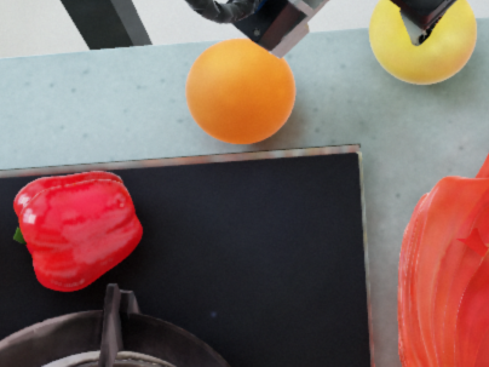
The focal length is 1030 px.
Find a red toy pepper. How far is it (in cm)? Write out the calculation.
Location: (78, 207)
Opposite edges: (27, 249), (130, 198)
Apparent size = sqrt((130 - 27)**2 + (249 - 198)**2) = 115 px
Actual size ~ 7.4 cm
Distance from the camera = focal length * actual size / apparent size = 1030 * 7.4 / 115 = 66.3 cm
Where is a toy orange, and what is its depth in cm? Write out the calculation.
Location: (230, 89)
Opposite edges: (192, 66), (286, 119)
Apparent size = sqrt((286 - 192)**2 + (119 - 66)**2) = 108 px
Actual size ~ 7.6 cm
Distance from the camera = focal length * actual size / apparent size = 1030 * 7.6 / 108 = 72.5 cm
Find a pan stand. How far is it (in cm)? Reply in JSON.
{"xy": [122, 320], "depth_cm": 66.8}
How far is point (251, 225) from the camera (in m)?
0.735
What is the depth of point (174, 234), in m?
0.734
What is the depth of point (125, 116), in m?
0.787
